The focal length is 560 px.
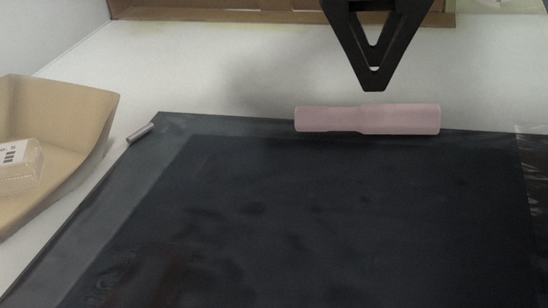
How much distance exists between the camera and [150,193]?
37.7cm

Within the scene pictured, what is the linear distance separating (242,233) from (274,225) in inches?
0.80

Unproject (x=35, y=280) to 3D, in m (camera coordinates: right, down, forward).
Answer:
(-0.134, 0.071, 0.315)

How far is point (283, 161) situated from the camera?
0.40 m

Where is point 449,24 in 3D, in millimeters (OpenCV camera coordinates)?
(185, -136, 591)

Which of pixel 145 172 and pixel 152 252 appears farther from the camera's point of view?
pixel 145 172

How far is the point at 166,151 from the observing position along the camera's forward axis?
1.384ft

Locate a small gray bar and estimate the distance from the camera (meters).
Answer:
(134, 136), 0.431 meters

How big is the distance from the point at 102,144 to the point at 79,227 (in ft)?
0.25

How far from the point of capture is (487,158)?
0.38 metres

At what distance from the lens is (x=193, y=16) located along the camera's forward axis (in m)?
0.68

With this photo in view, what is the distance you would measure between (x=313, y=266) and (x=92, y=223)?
0.14m

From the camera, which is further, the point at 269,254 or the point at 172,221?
the point at 172,221

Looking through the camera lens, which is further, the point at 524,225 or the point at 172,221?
the point at 172,221

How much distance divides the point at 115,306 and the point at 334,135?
8.11 inches

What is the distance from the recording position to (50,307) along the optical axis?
297 millimetres

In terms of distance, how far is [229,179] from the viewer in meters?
0.39

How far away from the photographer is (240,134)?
1.428 ft
